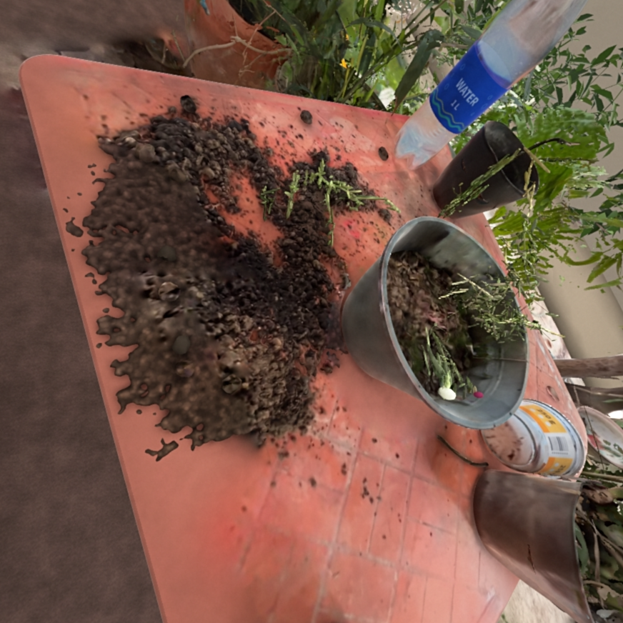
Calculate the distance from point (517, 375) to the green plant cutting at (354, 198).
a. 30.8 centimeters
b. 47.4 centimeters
a. 30.8 centimeters
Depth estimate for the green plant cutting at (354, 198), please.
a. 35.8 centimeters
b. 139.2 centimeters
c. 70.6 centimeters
a. 35.8 centimeters
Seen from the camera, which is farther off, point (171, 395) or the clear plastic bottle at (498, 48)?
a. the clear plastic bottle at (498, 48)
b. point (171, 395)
a. the clear plastic bottle at (498, 48)
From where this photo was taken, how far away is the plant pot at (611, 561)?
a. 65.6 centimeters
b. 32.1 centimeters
b. 32.1 centimeters
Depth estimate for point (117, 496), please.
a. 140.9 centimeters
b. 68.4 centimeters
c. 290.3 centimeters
b. 68.4 centimeters
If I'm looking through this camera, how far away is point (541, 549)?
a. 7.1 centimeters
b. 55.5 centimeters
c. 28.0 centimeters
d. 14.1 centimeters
c. 28.0 centimeters
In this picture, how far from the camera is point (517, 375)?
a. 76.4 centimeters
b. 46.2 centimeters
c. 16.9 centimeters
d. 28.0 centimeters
d. 28.0 centimeters
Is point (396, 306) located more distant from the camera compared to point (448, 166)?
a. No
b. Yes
a. No
